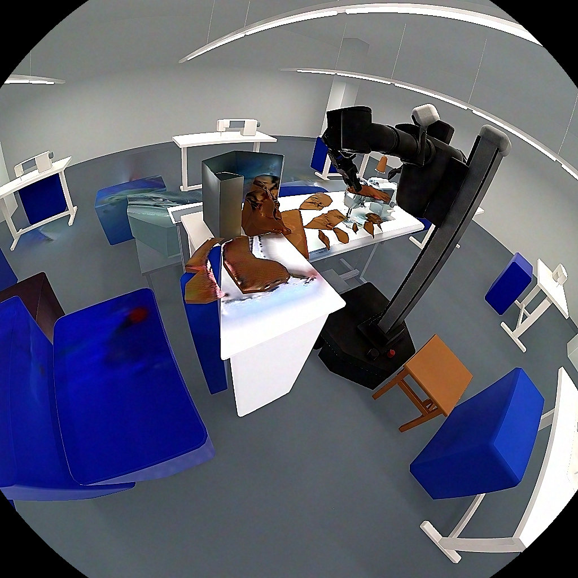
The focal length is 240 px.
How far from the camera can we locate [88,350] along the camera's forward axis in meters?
0.545

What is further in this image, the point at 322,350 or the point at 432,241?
the point at 322,350

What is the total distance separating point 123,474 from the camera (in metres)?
0.358

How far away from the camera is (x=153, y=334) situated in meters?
0.643

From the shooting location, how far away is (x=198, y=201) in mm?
1844

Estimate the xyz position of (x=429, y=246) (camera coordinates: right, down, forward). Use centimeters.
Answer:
(58.1, -17.4, 88.0)

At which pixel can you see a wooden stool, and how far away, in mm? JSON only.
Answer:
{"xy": [449, 384], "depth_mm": 993}

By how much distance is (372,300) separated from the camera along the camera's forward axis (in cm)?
155.8

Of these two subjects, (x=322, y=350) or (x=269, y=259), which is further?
(x=322, y=350)

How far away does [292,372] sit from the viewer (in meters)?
1.035

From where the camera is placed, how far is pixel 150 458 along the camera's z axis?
1.335ft

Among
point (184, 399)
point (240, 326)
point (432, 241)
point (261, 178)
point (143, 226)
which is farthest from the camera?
point (143, 226)

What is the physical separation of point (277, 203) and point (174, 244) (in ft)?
2.421

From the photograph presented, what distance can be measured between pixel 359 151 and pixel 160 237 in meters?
1.319

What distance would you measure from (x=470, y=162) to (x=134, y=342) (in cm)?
126.1

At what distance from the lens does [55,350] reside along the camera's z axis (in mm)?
501

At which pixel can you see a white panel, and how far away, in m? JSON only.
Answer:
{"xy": [238, 314], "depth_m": 0.674}

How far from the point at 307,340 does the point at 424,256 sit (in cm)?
60.6

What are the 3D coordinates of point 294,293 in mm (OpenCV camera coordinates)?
(17, 15, 766)
